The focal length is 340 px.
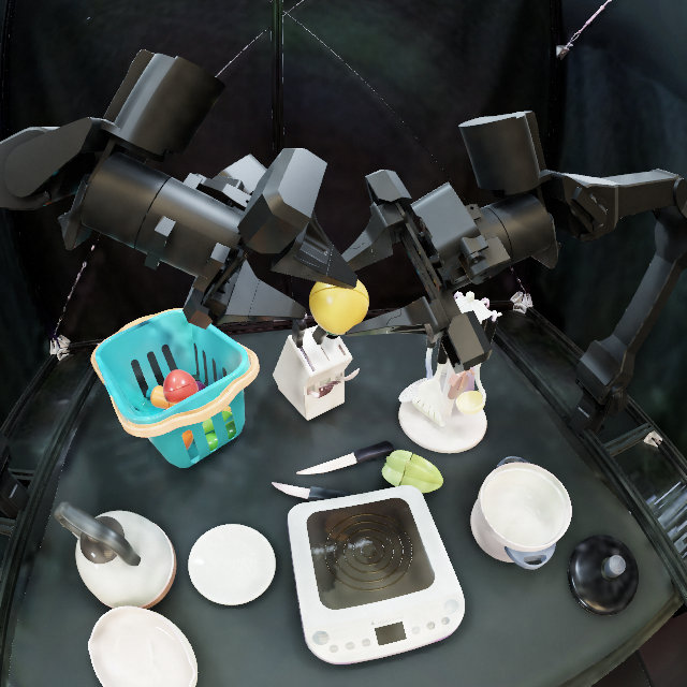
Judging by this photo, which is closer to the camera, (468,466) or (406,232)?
(406,232)

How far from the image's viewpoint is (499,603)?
0.257 meters

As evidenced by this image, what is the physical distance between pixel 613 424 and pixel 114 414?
0.879 m

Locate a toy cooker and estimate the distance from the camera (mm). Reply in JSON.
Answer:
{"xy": [378, 598], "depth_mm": 252}

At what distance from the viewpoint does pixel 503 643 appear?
217 mm

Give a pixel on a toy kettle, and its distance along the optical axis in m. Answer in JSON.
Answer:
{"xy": [144, 544], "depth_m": 0.262}

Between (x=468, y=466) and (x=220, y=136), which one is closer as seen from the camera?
(x=468, y=466)

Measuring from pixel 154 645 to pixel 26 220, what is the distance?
2.614 feet

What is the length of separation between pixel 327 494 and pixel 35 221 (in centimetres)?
78.1

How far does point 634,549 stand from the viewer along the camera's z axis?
0.266 meters

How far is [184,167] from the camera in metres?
0.518

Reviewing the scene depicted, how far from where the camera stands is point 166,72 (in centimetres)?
13.4

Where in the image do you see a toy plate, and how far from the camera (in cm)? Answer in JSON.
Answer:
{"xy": [238, 561], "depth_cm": 30.5}

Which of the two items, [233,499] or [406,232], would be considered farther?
[233,499]

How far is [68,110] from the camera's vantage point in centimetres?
38.3

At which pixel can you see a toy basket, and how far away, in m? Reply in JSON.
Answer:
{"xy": [144, 336], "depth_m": 0.489}

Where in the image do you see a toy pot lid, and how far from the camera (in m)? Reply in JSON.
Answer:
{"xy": [595, 557], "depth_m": 0.265}

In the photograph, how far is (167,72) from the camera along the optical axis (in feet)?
0.441

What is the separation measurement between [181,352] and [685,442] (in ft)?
3.138

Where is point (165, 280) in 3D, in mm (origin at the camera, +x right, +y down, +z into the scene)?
(-368, -130, 628)

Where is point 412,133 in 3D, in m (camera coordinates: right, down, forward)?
(0.131, -0.398, 0.548)

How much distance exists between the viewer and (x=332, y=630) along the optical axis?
8.92 inches
